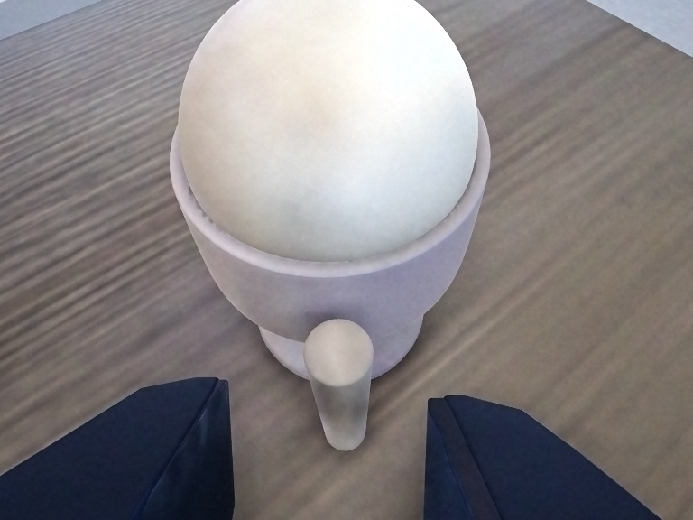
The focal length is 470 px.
Checking the spot at (281, 378) against the thin wooden peg, the one nearer my gripper is the thin wooden peg.
The horizontal offset in the image from the tool tip to the spot at (451, 323) is 0.027m right.
Looking down the gripper's axis, the fingertips are behind the spot at (605, 388) by 0.037m.
The forward distance from the fingertips along the tool axis to the spot at (451, 323) is 0.049m.
The side of the gripper that the spot at (605, 388) is on is the right.
